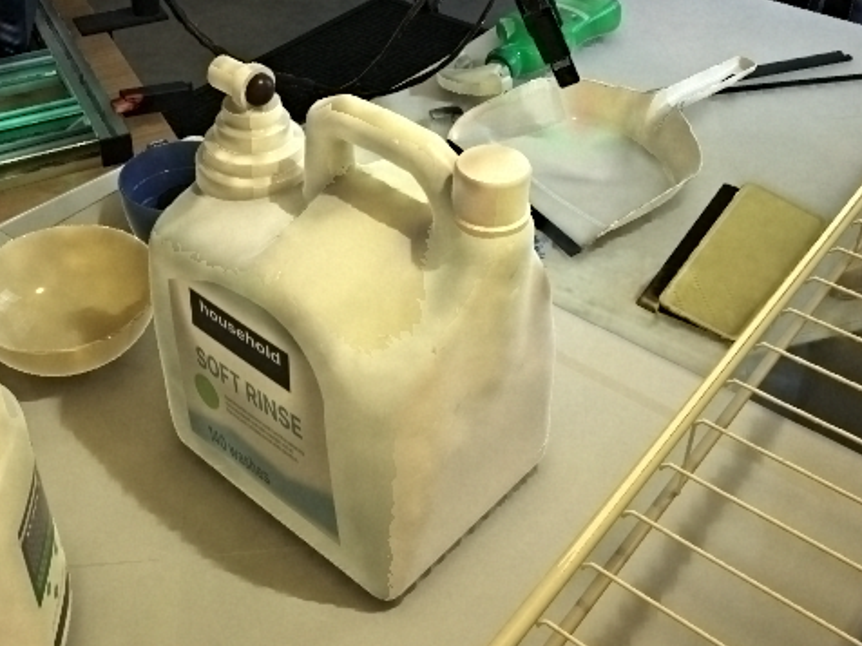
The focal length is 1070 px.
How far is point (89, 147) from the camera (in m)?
1.31
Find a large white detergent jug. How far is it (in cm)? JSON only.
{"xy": [404, 344], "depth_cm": 53.1}
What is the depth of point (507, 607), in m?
0.61
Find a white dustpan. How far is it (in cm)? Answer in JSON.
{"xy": [647, 158], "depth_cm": 115.0}
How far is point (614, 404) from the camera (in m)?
0.74
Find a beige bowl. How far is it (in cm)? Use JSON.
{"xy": [64, 283], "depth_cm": 83.6}
